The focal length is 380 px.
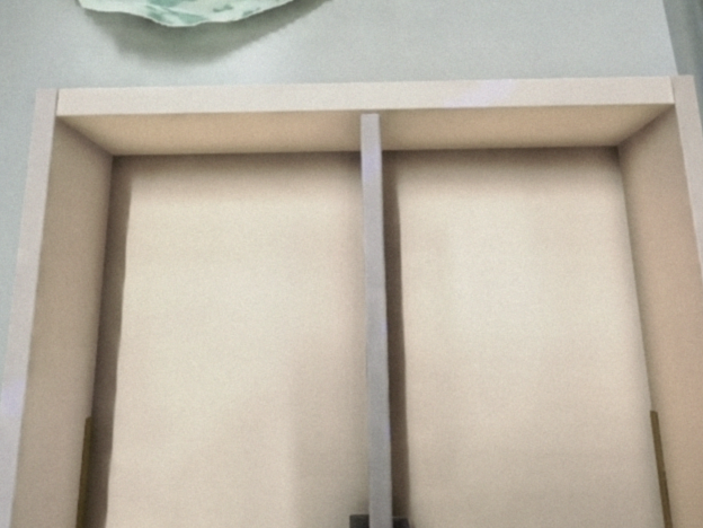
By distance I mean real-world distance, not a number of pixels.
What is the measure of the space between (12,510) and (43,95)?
4.18 inches

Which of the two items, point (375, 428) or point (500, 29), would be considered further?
point (500, 29)

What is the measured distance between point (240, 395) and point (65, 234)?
2.70 inches

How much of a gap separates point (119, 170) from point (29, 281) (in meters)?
0.048

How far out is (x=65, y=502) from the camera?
0.346 ft

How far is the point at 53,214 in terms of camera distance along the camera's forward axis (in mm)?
102

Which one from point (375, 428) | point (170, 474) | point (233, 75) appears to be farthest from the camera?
point (233, 75)

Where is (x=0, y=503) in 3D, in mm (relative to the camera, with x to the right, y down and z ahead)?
(-83, 57, 89)

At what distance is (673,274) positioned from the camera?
4.12 inches

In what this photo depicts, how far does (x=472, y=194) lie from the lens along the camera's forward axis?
0.125 metres

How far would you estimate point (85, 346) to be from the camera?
11.4 centimetres

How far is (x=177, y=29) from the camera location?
0.160 metres

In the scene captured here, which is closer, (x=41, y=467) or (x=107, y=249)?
(x=41, y=467)

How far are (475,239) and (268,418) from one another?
3.40 inches

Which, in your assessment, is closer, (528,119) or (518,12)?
(528,119)

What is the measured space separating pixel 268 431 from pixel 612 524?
0.342ft

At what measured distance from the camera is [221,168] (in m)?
0.127

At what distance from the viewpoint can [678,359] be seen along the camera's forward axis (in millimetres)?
104

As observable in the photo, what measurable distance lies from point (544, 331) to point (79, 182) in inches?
5.88

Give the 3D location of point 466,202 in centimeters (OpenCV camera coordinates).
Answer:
(3.8, -2.0, 12.5)

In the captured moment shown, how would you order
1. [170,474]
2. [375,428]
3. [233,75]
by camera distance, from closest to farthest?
[375,428]
[170,474]
[233,75]

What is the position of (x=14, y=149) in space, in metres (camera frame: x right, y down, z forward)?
(-0.137, -0.047, 0.152)

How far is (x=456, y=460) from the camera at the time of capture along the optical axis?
0.113 meters
